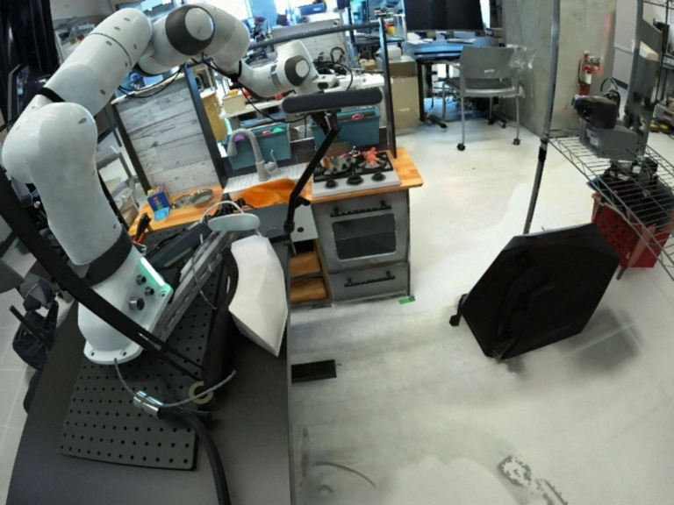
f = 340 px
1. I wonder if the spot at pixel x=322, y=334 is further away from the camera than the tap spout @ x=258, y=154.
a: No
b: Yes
b
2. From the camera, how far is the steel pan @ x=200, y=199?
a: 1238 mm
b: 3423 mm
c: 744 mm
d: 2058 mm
a
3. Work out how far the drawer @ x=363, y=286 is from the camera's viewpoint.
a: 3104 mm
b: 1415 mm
b
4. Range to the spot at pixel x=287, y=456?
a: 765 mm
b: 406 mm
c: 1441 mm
b
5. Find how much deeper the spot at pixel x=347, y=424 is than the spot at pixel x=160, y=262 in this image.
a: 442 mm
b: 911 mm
a
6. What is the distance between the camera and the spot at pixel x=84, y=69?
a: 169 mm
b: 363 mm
b
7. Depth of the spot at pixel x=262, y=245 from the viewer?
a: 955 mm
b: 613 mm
b
